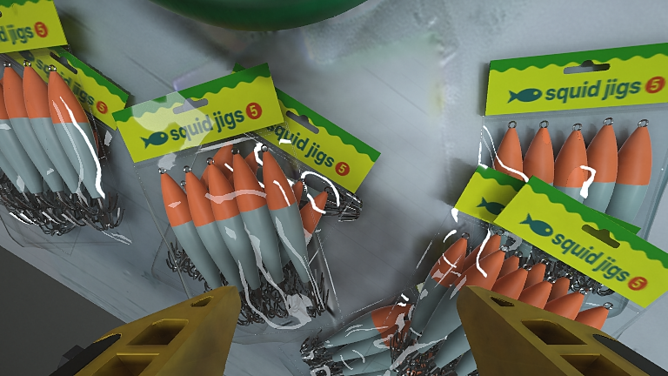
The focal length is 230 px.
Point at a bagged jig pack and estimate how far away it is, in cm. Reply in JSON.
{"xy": [210, 139], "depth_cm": 12.5}
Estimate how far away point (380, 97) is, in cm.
14.5
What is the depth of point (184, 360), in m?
0.064
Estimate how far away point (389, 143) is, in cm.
15.2
